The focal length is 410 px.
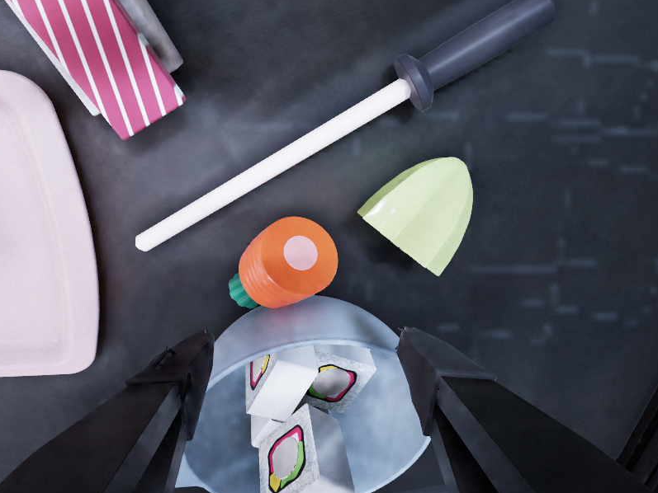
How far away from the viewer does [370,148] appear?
0.185 metres

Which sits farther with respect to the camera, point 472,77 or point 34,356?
point 34,356

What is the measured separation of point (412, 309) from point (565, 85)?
0.132 metres

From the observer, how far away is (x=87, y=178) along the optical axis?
6.59 inches

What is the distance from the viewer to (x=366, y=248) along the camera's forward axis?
21.3 centimetres

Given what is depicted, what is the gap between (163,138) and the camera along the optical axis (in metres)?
0.165

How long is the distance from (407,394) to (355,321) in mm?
70

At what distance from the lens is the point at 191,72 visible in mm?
154

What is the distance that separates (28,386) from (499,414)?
240mm

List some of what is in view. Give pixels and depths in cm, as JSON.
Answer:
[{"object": "pink striped block", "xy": [87, 25], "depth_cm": 11.6}, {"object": "white sushi slice", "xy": [322, 467], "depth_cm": 17.9}, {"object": "dark handled utensil", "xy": [452, 67], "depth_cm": 15.3}]

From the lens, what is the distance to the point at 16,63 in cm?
14.0

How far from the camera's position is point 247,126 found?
169 mm

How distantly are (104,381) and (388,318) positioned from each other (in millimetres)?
164

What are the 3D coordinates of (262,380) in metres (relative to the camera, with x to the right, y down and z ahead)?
(-0.032, 0.063, 0.197)

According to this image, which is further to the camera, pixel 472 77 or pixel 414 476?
pixel 414 476

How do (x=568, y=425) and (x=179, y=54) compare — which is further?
(x=568, y=425)

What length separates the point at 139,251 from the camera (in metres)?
0.190

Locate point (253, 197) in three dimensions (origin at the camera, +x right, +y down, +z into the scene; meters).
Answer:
(-0.035, -0.023, 0.186)
